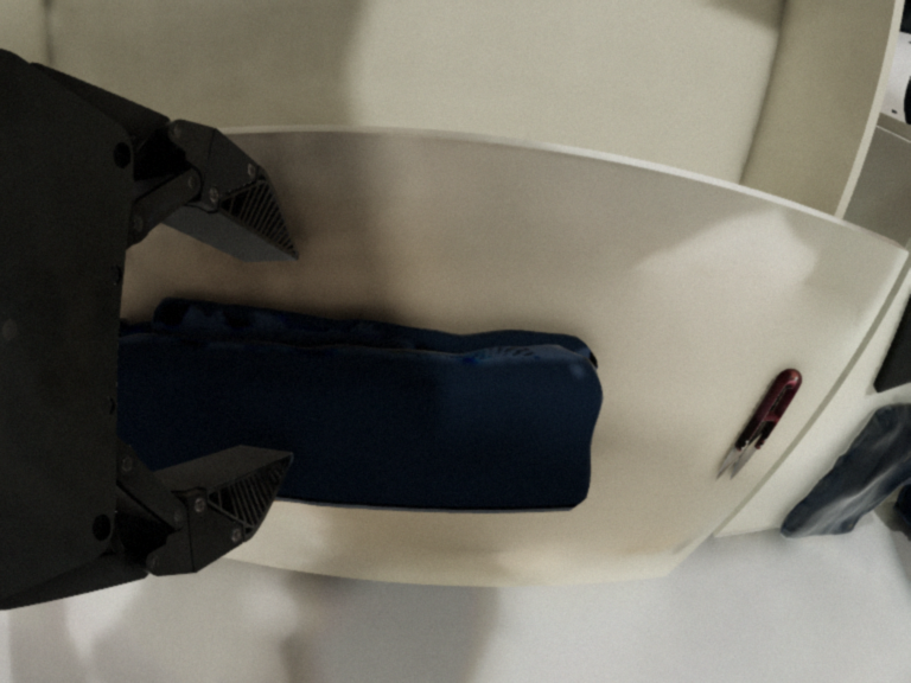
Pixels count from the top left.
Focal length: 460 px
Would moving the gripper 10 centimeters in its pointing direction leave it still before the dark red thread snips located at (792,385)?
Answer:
no
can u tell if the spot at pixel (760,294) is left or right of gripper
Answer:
right
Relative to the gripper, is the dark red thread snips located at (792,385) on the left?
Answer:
no
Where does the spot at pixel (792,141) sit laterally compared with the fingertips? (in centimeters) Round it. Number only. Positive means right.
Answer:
+34
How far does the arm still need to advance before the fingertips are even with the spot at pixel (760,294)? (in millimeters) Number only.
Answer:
35
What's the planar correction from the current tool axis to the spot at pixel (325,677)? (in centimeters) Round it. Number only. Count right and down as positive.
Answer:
[-7, +32]
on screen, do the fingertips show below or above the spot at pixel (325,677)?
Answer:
above
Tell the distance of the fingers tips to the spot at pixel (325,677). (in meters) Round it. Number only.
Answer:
0.37
